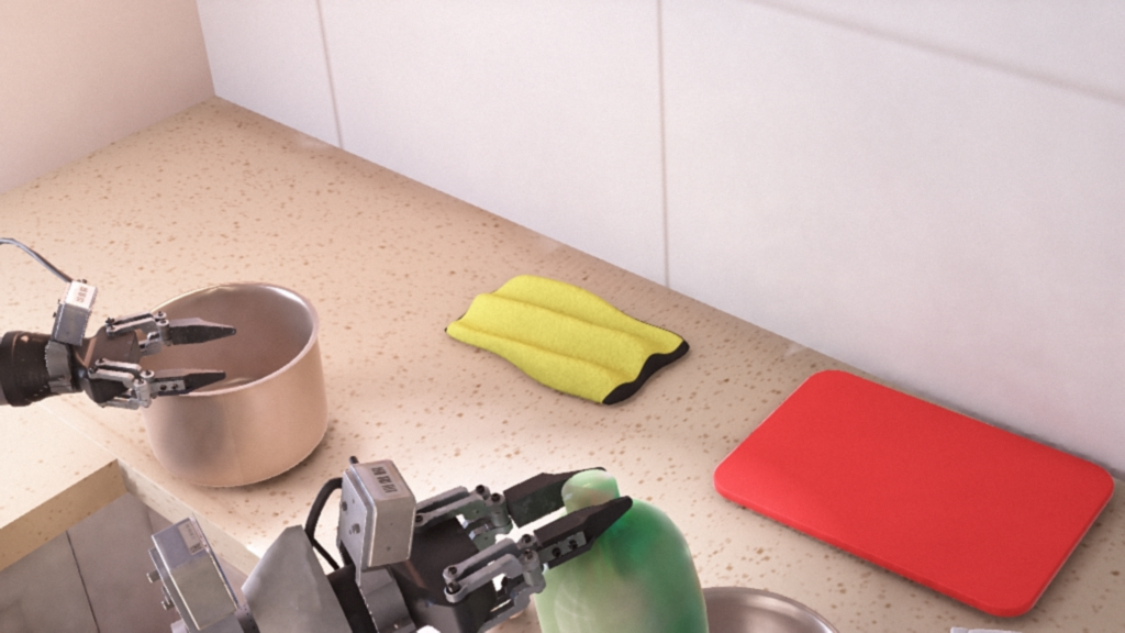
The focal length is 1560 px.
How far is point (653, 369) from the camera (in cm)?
174.4
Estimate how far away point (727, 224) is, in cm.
177.3
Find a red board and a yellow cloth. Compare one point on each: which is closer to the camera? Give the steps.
Red board: pixel (883, 463), depth ≈ 157.7 cm
Yellow cloth: pixel (554, 320), depth ≈ 179.5 cm
Comparison: 157.7 < 179.5
Closer: red board
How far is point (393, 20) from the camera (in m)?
2.02
